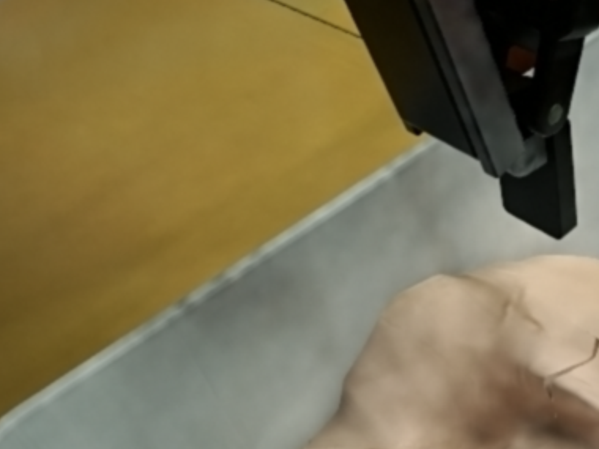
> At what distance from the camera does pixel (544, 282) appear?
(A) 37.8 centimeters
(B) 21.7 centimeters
(A)
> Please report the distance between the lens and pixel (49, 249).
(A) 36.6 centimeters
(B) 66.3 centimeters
(B)
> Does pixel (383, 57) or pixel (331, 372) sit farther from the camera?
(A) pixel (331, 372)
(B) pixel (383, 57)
(A)
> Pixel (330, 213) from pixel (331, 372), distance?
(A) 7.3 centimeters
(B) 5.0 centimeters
(A)
